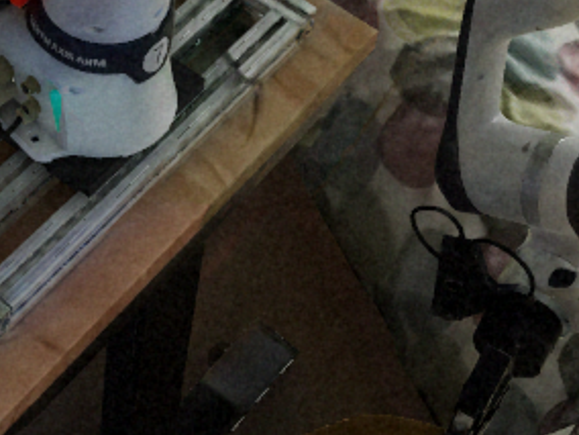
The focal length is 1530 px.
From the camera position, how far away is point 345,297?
235.8 centimetres

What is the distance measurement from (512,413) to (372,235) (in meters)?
0.350

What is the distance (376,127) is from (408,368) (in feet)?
1.097

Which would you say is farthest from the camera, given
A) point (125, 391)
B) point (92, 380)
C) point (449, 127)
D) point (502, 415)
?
point (92, 380)

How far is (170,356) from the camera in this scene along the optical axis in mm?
1714

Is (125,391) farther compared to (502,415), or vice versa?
(502,415)

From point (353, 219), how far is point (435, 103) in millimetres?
208

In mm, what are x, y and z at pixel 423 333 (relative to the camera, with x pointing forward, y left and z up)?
(2020, -176, -153)

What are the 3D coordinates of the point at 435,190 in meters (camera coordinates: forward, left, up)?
(2.046, -0.195, 0.035)

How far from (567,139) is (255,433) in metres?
0.871

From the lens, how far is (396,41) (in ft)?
6.926

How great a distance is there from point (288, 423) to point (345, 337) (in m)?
0.174

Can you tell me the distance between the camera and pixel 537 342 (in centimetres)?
148.3

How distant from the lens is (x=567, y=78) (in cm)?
210.8

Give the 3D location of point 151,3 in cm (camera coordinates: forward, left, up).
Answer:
(127.5, 11.5, 17.9)

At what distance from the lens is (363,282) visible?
2142mm

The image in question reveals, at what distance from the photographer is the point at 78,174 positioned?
1380mm

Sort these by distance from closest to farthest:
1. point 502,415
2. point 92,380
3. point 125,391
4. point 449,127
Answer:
point 449,127
point 125,391
point 502,415
point 92,380

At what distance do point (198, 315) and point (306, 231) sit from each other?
0.775ft

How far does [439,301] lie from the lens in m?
1.566

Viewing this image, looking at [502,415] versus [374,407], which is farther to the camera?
[374,407]

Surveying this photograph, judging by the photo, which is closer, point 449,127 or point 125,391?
point 449,127

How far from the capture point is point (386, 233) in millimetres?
2104
